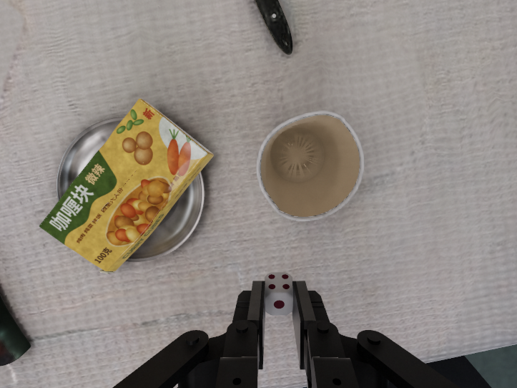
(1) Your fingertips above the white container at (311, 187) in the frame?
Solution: No.
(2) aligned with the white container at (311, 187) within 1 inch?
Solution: no
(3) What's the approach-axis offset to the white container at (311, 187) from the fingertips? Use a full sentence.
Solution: The forward offset of the white container at (311, 187) from the gripper's fingertips along the gripper's axis is 4.2 inches.
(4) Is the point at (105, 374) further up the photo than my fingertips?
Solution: No.
